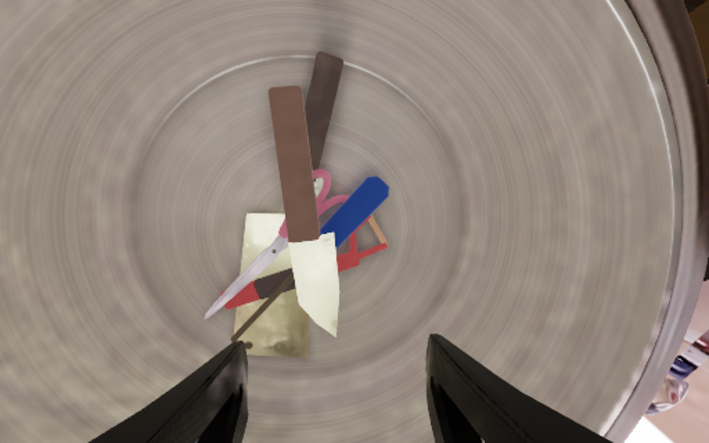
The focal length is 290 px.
> Which is farther away in this picture, the vegetable peeler at column 247, row 292 or the kitchen knife at column 292, row 132?
A. the kitchen knife B. the vegetable peeler
B
> Which is farther away in this picture, the spot at pixel column 367, row 428 or the spot at pixel column 161, row 25?
A. the spot at pixel column 161, row 25 B. the spot at pixel column 367, row 428
B
> Which is farther away in this picture, the spot at pixel column 104, row 26 or the spot at pixel column 94, row 172?
A. the spot at pixel column 94, row 172 B. the spot at pixel column 104, row 26
A
> Which is farther away in this picture, the spot at pixel column 297, row 118 or the spot at pixel column 179, row 254?
A. the spot at pixel column 297, row 118 B. the spot at pixel column 179, row 254
B
> What depth does the camera see the blue handled screwdriver at column 348, row 213 at?
A. 0.13 metres B. 0.19 metres C. 0.09 metres D. 0.27 metres
D
